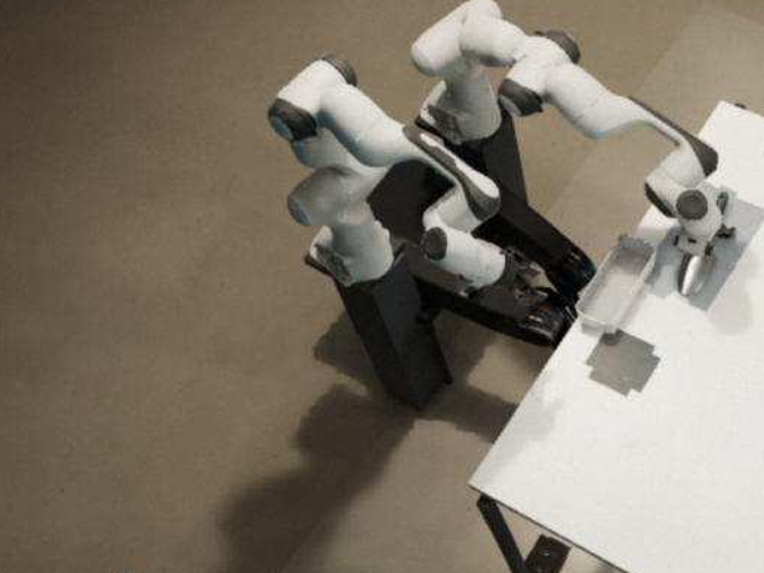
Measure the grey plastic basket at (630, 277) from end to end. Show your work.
Real size ~ 25.3 cm
Endpoints: (589, 325), (643, 239)
Size in the image = sqrt((643 - 589)**2 + (325 - 239)**2) = 102 px
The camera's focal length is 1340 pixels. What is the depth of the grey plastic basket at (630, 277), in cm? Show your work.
Depth = focal length * real size / size in the image = 1340 * 25.3 / 102 = 332.4 cm
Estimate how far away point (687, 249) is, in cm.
309.7
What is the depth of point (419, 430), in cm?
401.4
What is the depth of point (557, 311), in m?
3.521
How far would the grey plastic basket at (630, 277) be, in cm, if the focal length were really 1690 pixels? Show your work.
Depth = focal length * real size / size in the image = 1690 * 25.3 / 102 = 419.2 cm
